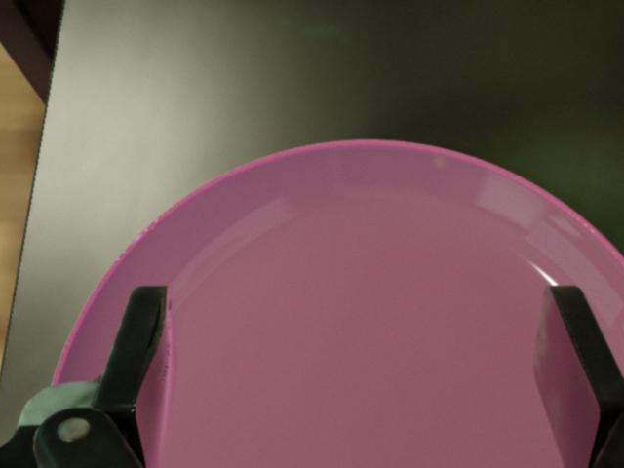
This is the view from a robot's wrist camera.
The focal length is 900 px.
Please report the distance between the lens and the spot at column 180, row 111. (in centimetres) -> 30.8
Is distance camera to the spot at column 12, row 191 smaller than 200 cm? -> Yes.
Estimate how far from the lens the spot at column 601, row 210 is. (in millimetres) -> 292
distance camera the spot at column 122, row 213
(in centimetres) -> 29.7
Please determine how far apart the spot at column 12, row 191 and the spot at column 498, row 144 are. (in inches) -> 34.0
